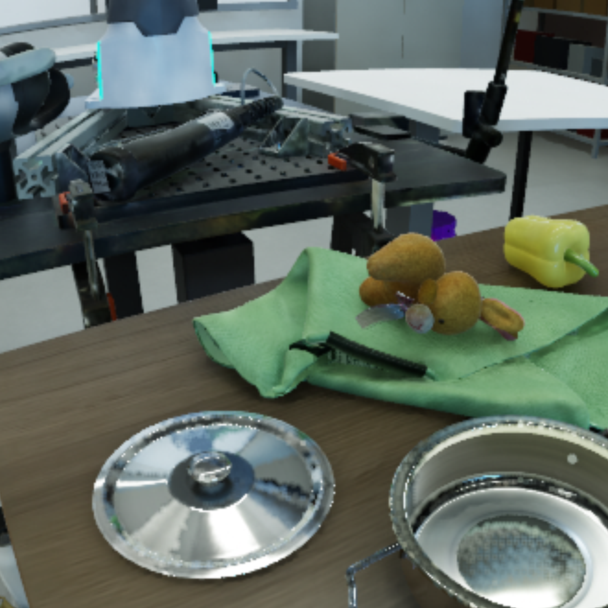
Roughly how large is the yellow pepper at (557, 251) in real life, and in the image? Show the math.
Actual size ≈ 5.9 cm
Endpoints: (505, 251), (587, 251)
Apparent size = 587 - 505 = 82 px
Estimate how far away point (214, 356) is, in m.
0.323
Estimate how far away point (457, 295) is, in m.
0.308
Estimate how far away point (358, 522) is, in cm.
23.2
